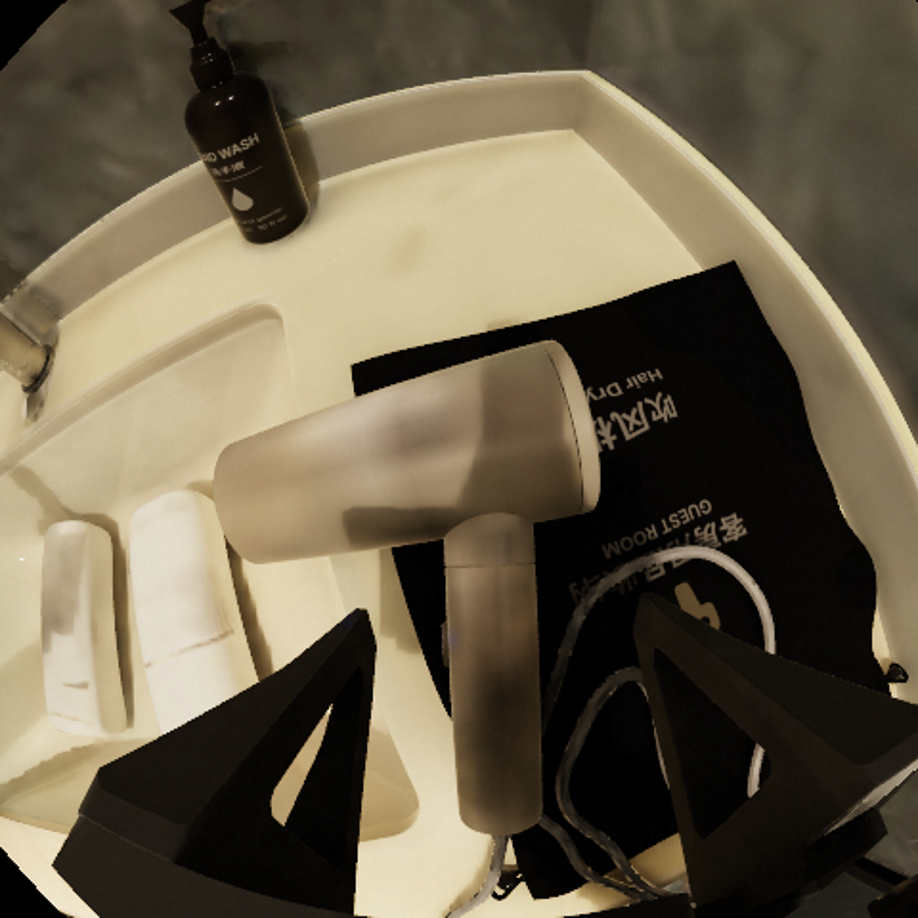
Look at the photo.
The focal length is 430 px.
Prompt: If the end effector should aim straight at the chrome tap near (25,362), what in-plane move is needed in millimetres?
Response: 403 millimeters to the left; 74 millimeters up.

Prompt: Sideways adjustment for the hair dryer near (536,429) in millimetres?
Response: 13 millimeters to the right.

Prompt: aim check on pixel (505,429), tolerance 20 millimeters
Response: No.

